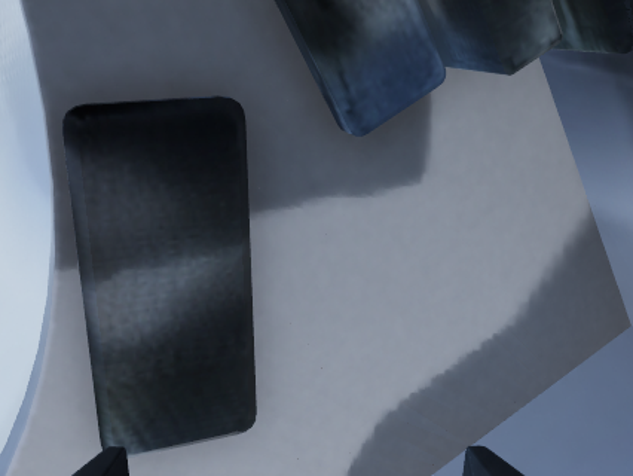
- I'm curious how wide the black rectangular slab at (183, 368) is. In centimetres, please. Answer in JSON.
- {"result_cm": 4.1}
- how big is the black rectangular slab at (183, 368) lengthwise
In centimetres, please. Answer in JSON.
- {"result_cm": 9.0}
